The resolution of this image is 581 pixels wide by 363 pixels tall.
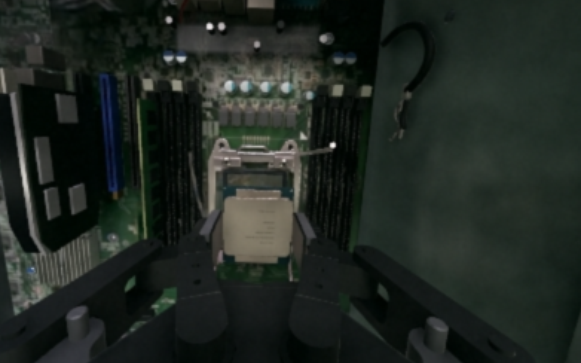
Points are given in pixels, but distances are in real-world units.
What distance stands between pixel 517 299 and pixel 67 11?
0.976 ft

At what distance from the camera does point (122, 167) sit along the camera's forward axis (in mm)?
177

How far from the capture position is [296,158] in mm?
197

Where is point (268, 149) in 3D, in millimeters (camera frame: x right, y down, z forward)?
(-21, -26, 188)

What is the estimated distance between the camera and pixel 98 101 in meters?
0.164

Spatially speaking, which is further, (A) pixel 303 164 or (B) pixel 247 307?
(A) pixel 303 164

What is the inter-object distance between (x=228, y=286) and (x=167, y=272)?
37 mm

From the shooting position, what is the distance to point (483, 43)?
0.111 m

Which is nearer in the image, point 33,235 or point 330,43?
point 33,235

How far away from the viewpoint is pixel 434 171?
14.0 centimetres

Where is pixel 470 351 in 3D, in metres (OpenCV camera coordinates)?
(0.044, 0.043, 0.073)

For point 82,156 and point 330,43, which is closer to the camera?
point 82,156

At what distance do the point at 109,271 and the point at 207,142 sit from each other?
12.4 cm

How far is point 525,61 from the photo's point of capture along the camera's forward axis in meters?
0.096

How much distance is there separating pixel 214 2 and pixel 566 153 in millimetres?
188

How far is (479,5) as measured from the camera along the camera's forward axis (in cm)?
11.2

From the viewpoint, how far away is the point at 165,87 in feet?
0.507
